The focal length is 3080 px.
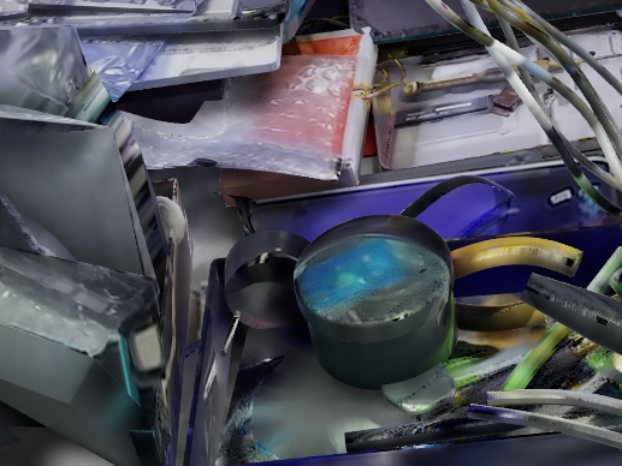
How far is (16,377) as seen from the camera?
3.858 ft

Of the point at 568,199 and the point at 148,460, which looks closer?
the point at 148,460

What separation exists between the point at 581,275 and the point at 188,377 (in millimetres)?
169

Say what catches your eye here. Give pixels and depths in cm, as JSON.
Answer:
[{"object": "jar", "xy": [403, 278], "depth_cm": 122.3}]

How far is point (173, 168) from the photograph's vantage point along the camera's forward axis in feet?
4.551

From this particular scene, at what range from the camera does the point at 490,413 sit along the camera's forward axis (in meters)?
1.178

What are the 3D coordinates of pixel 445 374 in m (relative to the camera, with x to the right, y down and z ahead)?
(0.054, 0.057, 1.233)

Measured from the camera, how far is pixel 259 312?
4.167 ft

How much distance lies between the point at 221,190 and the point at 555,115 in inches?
5.93

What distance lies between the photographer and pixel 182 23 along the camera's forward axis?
4.421 feet

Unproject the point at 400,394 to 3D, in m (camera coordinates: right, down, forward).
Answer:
(0.035, 0.064, 1.229)

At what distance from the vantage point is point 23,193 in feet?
4.077

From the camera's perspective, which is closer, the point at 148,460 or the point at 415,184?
the point at 148,460

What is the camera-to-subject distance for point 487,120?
53.64 inches

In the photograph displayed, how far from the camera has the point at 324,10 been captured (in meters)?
1.436

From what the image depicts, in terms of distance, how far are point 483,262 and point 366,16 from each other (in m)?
0.188

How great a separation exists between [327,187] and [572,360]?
0.160 meters
